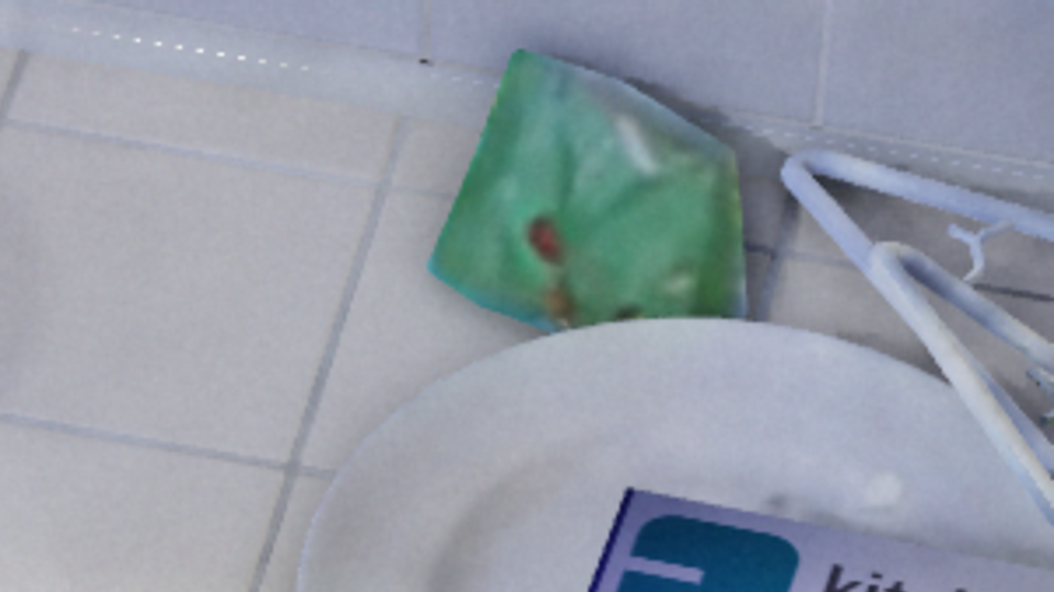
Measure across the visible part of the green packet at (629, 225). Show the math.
Real span ≈ 8.3 cm
Endpoints: (470, 161), (745, 272)
Span in the image = √((745 - 470)² + (272 - 161)²) = 297 px
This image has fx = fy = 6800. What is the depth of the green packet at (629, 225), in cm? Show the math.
Distance from the camera = focal length × real span / span in the image = 6800 × 8.3 / 297 = 190.0 cm
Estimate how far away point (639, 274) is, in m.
1.856
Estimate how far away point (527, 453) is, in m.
1.811
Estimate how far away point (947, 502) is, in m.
1.792
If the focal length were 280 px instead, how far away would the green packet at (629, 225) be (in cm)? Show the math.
Distance from the camera = focal length × real span / span in the image = 280 × 8.3 / 297 = 7.8 cm
